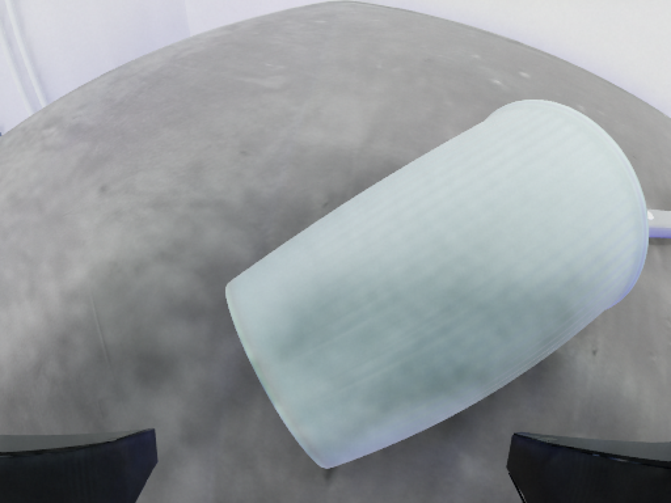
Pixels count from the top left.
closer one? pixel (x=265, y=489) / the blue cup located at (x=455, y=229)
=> The blue cup located at (x=455, y=229)
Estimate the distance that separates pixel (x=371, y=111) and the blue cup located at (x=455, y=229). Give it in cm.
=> 19.4cm
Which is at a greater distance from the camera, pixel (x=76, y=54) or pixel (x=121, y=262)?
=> Pixel (x=76, y=54)
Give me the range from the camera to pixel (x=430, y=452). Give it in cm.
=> 9.7cm
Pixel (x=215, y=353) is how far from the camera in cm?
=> 12.0cm
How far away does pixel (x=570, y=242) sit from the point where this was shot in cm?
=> 6.6cm
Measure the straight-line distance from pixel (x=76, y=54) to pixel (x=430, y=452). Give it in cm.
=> 118.9cm
